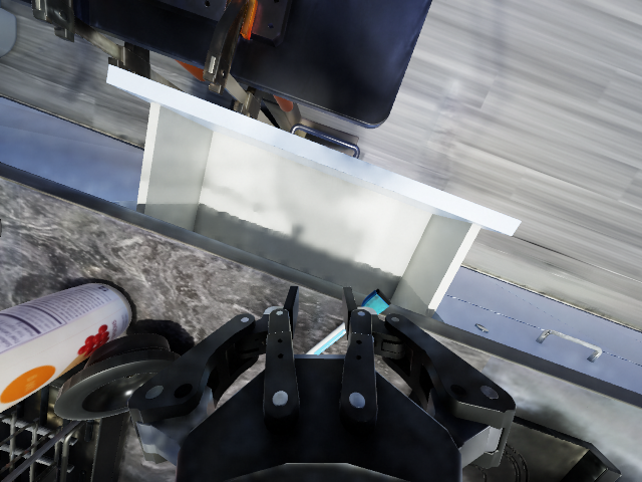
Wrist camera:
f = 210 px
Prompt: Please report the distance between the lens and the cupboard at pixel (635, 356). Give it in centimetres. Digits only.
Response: 49.1

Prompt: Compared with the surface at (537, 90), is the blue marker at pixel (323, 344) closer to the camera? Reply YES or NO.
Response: YES.

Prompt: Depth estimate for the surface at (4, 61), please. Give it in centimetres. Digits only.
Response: 100.6

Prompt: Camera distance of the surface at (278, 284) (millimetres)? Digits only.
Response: 223

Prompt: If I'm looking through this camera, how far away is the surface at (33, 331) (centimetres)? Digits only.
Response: 16.4

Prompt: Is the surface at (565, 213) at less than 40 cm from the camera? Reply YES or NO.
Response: NO.

